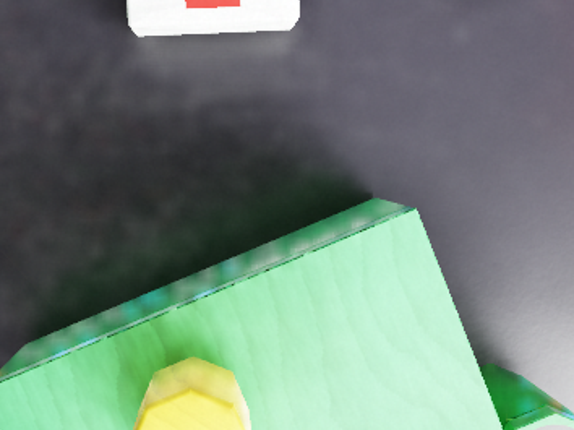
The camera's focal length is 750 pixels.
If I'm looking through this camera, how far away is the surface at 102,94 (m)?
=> 0.161
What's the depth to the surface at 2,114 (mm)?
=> 159
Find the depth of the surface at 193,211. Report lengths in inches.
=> 6.5
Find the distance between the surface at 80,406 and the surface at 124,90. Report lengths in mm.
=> 68
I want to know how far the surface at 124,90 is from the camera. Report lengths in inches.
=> 6.3
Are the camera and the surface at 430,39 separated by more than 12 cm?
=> yep
